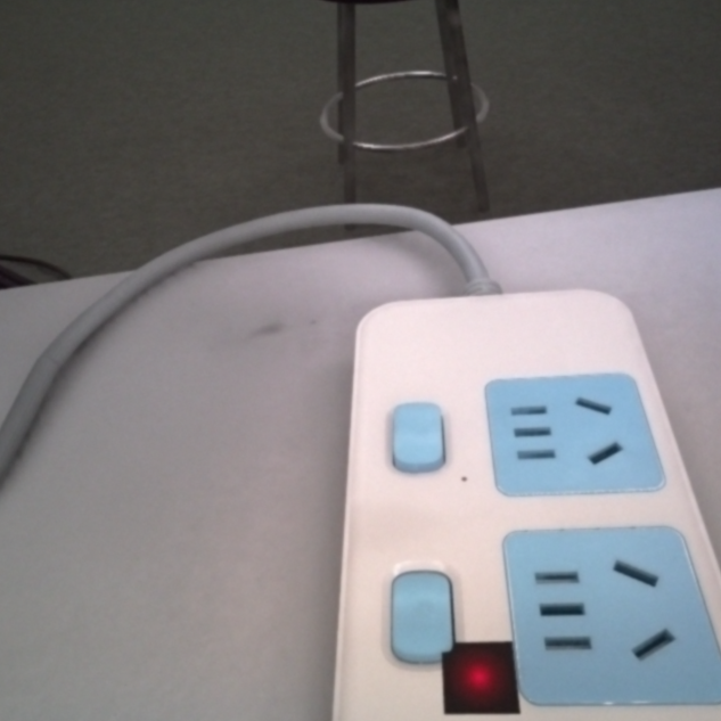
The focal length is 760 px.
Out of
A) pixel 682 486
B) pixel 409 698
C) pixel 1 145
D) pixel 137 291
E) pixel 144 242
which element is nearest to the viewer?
pixel 409 698

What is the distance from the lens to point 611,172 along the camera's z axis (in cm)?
147.7

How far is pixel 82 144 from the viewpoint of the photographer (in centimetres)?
183.3

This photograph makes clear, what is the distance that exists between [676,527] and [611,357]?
4.8cm

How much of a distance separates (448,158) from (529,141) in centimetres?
17.6

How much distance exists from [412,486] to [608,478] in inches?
1.57

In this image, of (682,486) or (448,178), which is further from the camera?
(448,178)

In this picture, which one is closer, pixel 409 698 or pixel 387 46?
pixel 409 698

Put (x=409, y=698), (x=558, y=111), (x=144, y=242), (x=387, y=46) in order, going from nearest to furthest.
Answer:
(x=409, y=698)
(x=144, y=242)
(x=558, y=111)
(x=387, y=46)

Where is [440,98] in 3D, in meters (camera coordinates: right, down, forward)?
(0.188, -0.616, 1.794)

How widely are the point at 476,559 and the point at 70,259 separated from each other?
1.47 meters

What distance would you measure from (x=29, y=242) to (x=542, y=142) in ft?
3.51

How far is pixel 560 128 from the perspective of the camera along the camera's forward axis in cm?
162.6

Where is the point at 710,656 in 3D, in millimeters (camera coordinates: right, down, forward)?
(58, 49, 127)

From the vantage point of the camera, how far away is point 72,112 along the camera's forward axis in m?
1.98

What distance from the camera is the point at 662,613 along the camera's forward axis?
133 millimetres

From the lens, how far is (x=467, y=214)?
4.680 feet

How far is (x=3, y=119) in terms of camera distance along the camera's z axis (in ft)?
6.55

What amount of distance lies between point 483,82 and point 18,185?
1.11m

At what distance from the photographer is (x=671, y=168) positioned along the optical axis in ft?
4.80

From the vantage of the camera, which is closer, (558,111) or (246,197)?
(246,197)

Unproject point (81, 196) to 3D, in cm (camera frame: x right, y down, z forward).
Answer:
(-60.3, -35.4, 164.5)

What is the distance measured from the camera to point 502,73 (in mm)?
1855
